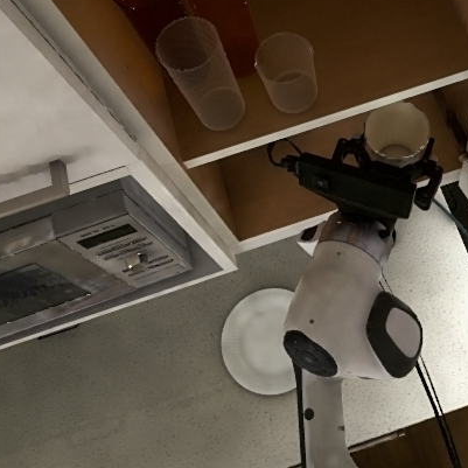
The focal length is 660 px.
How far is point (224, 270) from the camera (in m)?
1.00
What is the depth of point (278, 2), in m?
0.80
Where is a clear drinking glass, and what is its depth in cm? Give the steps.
Location: (194, 54)
Opposite edges: (178, 86), (228, 61)
Apparent size = √((228 − 178)² + (86 − 61)²) = 56 px
Real size ≈ 5.5 cm
Depth = focal length × real size / apparent size = 660 × 5.5 / 56 = 64.8 cm
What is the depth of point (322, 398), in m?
0.83
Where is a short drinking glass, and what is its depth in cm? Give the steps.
Location: (280, 58)
Opposite edges: (281, 32), (290, 113)
Apparent size = √((290 − 281)² + (113 − 32)²) = 81 px
Real size ≈ 8.9 cm
Depth = focal length × real size / apparent size = 660 × 8.9 / 81 = 72.5 cm
